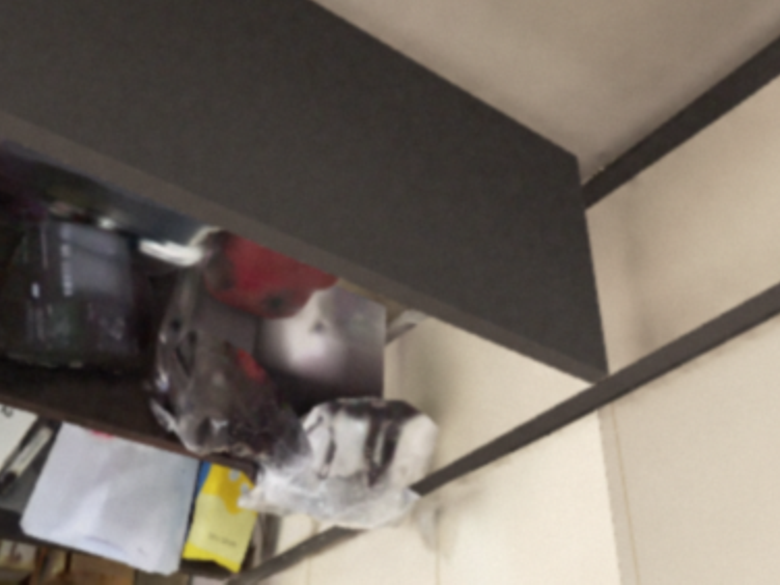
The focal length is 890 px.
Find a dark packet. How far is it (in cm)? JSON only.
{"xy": [40, 305], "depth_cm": 95.9}
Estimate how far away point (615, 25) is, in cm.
97.4
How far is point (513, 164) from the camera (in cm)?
97.1
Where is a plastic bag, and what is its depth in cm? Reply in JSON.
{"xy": [378, 467], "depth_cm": 109.4}
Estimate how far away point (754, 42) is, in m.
1.00
